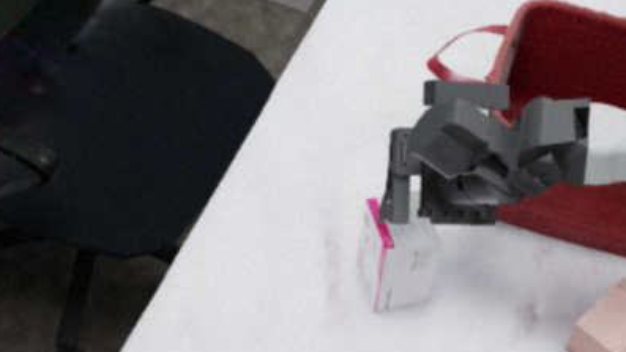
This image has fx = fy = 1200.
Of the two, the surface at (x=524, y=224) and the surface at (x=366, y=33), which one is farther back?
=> The surface at (x=366, y=33)
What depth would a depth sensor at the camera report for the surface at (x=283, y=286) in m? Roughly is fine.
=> 1.4 metres
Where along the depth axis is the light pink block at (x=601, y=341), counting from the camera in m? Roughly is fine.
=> 1.3 metres
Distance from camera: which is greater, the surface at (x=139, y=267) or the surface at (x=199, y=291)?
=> The surface at (x=139, y=267)
